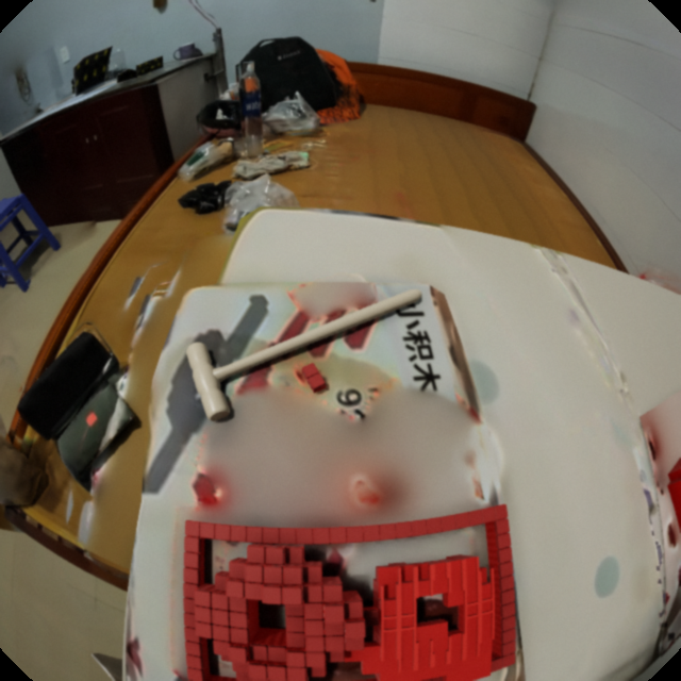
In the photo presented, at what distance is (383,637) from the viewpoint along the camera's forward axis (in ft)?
0.272

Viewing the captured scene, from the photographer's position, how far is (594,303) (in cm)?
23.1

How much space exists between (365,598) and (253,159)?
1130mm

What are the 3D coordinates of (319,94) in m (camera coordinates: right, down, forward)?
(-0.100, -1.192, 1.206)

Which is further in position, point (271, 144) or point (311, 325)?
point (271, 144)

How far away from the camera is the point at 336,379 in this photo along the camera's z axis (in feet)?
0.547

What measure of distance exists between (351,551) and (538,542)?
0.105 meters

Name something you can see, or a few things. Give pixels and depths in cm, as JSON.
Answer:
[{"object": "small cream mallet", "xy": [213, 411], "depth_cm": 14.0}, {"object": "crumpled bag", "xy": [294, 109], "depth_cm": 99.6}, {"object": "dark grey case", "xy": [108, 410], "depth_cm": 41.4}]

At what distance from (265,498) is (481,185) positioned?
3.911ft

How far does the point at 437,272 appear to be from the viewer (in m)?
0.228

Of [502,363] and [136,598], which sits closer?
[136,598]

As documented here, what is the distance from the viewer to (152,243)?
687 mm

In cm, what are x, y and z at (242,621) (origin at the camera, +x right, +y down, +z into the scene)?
(-3.6, 10.3, 7.9)

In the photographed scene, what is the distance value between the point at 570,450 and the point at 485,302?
0.121m

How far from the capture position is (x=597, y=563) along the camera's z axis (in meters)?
0.112

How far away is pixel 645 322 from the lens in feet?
0.749

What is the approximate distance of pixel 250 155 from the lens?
952 mm

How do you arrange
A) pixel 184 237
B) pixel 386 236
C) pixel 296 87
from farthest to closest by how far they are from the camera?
pixel 296 87 → pixel 184 237 → pixel 386 236
